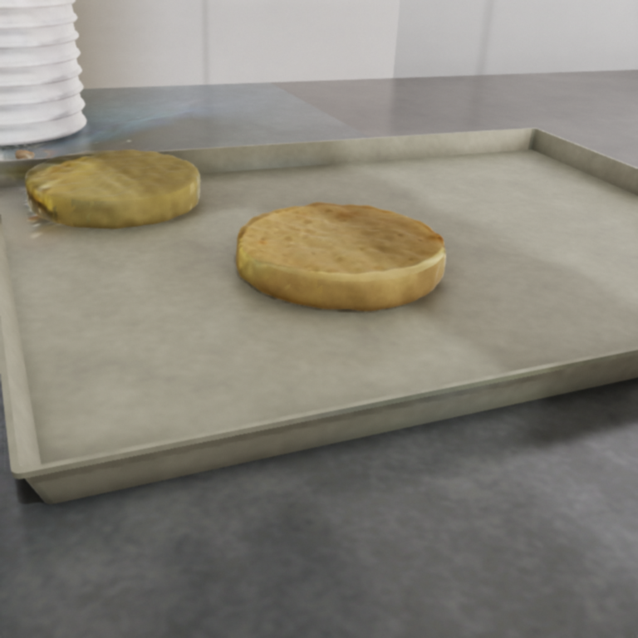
<question>How distant is the thick round disc located at (139, 186) from the thick golden-brown disc located at (299, 271) (cm)? Tell me briefly.</question>
<answer>Estimated: 11.2 centimeters.</answer>
<question>Tell me whether the thick round disc located at (139, 186) is closer to the camera than the thick golden-brown disc located at (299, 271). Yes or no?</question>
<answer>no</answer>
<question>From the camera's point of view, which is nearer: the surface at (63, 18) or the surface at (316, 543)? Tell me briefly.</question>
<answer>The surface at (316, 543) is in front.</answer>
<question>From the surface at (94, 321), how far is the surface at (63, 18) (cm)? Tell me briefly.</question>
<answer>Around 27.2 centimeters.</answer>
<question>How much distance separates the camera from the surface at (94, 321) (cm)? Tell me briefly.</question>
<answer>I'd estimate 26.3 centimeters.</answer>
<question>Tell me how far into the scene the surface at (555, 161) sits, measured from the camera. Use cm. Tell me briefly.</question>
<answer>Estimated at 47.1 centimeters.</answer>
<question>So how far away from us is the surface at (170, 450) in this picture (cm)? Tell me briefly.</question>
<answer>It's about 18.9 centimeters away.</answer>
<question>Please give distance of the surface at (170, 450) from the surface at (555, 161). Use cm. Tell me briefly.</question>
<answer>My estimate is 35.8 centimeters.</answer>
